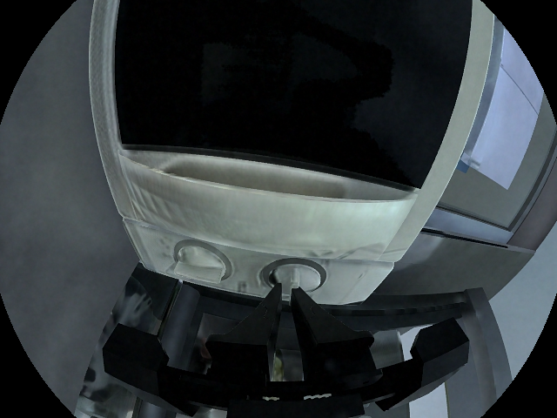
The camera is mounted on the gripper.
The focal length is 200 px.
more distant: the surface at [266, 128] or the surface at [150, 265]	the surface at [150, 265]
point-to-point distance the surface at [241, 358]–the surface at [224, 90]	12.4 cm
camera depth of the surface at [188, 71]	6.9 cm
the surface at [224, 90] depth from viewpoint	7.5 cm
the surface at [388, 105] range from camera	7.2 cm
